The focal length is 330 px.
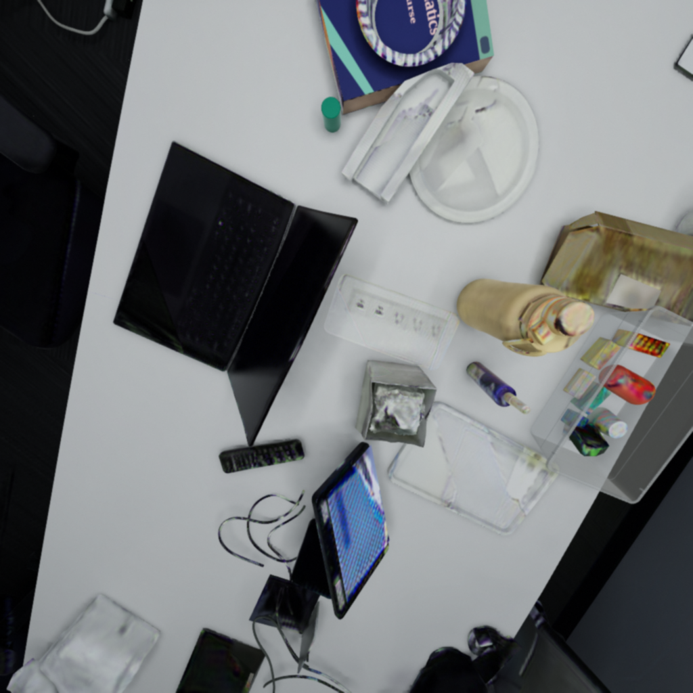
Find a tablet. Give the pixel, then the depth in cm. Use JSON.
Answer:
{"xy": [342, 506], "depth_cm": 56.3}

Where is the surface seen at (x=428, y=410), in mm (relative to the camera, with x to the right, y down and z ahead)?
(138, 107, 545)

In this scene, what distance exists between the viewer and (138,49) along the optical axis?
0.527 metres

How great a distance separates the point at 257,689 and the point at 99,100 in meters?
1.998

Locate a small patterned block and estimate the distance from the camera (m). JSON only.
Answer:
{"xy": [646, 343], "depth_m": 0.605}

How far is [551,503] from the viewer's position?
743 mm

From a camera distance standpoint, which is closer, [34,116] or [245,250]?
[245,250]

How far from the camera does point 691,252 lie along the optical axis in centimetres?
52.8

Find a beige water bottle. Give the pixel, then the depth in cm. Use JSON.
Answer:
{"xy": [522, 313], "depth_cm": 41.9}

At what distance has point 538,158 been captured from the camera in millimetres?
570

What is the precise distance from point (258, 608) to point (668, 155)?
128.1cm

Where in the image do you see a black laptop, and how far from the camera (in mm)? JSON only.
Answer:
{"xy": [206, 233], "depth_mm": 583}

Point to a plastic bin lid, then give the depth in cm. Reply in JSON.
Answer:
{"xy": [486, 477], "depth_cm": 71.8}

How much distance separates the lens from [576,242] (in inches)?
21.31

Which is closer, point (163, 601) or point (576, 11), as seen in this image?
point (576, 11)

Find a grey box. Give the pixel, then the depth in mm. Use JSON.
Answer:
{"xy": [383, 396], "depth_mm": 537}

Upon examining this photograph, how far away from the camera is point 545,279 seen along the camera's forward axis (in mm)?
581

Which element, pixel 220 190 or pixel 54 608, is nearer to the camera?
pixel 220 190

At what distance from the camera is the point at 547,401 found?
2.237ft

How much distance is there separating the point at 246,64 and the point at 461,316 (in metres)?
0.561

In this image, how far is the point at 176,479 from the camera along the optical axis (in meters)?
0.722

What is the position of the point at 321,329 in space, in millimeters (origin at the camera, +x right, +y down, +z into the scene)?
(-50, -33, 642)

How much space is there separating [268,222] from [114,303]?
33.9 centimetres
